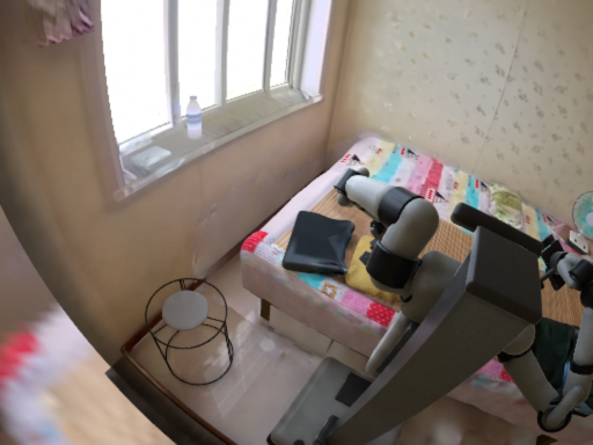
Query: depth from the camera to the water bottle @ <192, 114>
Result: around 4.0ft
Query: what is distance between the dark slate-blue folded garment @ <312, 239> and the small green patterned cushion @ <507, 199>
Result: around 4.8ft
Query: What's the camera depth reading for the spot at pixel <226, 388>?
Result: around 4.1ft
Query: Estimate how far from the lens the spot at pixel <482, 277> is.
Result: around 1.0ft
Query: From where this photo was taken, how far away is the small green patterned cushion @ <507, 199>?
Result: around 5.6ft
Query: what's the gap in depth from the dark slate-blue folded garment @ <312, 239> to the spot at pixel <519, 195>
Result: around 2.0ft
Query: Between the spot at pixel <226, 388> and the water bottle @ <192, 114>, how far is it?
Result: around 4.1ft
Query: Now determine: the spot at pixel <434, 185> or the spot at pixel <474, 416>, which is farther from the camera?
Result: the spot at pixel <434, 185>
